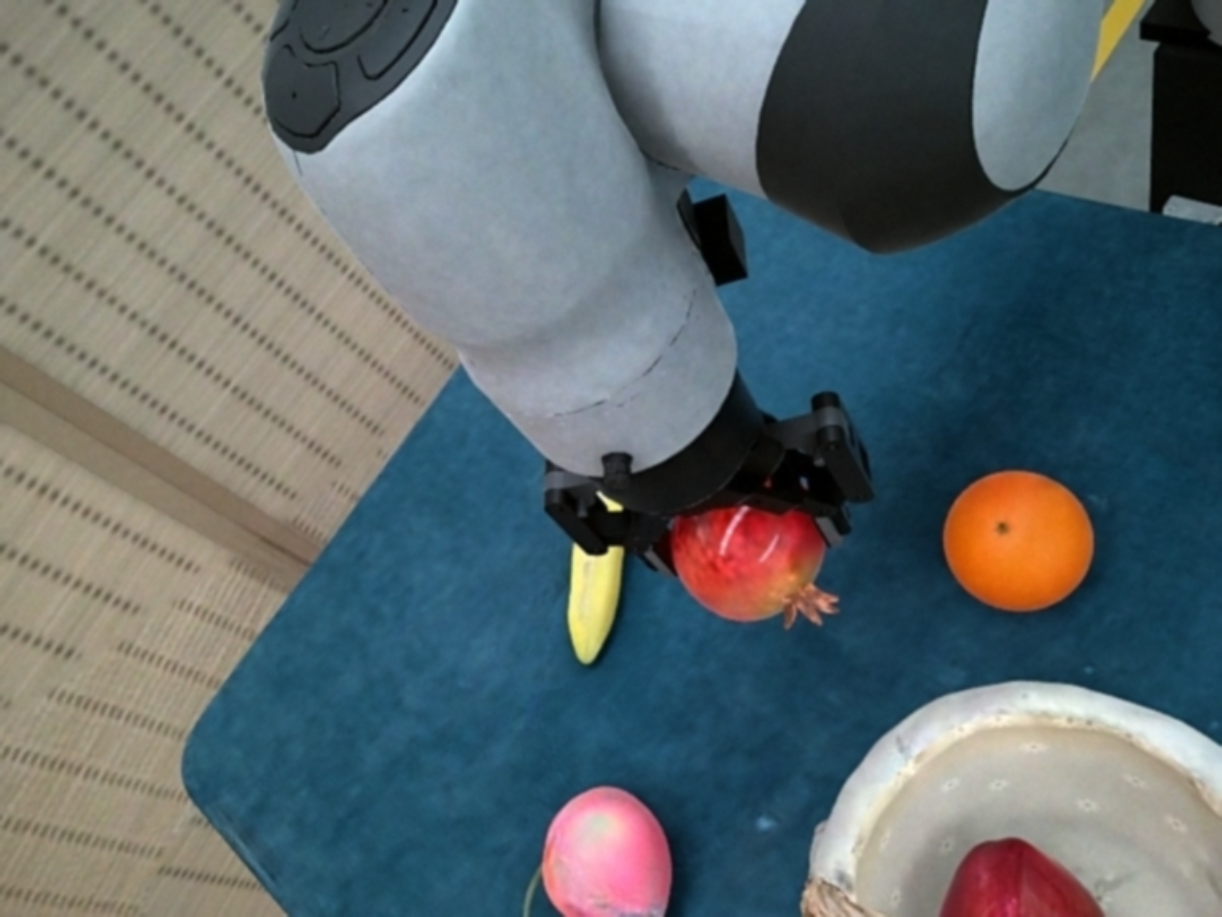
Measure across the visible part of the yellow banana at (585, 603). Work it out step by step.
Real size ≈ 3.2 cm
Endpoints: (569, 602), (617, 606)
Size in the image = √((617 - 569)² + (606 - 602)²) = 48 px
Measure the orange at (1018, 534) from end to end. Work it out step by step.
Real size ≈ 7.7 cm
Endpoints: (1018, 471), (1018, 610)
Size in the image = 610 - 471 = 139 px
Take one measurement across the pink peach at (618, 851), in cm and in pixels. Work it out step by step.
Real size ≈ 7.0 cm
Endpoints: (544, 851), (667, 851)
Size in the image = 667 - 544 = 123 px
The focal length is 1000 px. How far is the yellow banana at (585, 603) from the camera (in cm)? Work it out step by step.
Distance from the camera = focal length · real size / size in the image = 1000 · 3.2 / 48 = 66.7 cm
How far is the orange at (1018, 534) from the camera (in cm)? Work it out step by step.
Distance from the camera = focal length · real size / size in the image = 1000 · 7.7 / 139 = 55.4 cm
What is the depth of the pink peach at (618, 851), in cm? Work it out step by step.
Distance from the camera = focal length · real size / size in the image = 1000 · 7.0 / 123 = 56.9 cm
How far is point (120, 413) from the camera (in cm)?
98.9
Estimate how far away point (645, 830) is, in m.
0.560
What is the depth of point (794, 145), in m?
0.247
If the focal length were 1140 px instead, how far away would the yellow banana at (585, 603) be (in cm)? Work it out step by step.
Distance from the camera = focal length · real size / size in the image = 1140 · 3.2 / 48 = 76.0 cm
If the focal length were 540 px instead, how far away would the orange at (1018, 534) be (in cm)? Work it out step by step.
Distance from the camera = focal length · real size / size in the image = 540 · 7.7 / 139 = 29.9 cm
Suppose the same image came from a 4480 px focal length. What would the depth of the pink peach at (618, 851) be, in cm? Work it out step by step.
Distance from the camera = focal length · real size / size in the image = 4480 · 7.0 / 123 = 255.0 cm
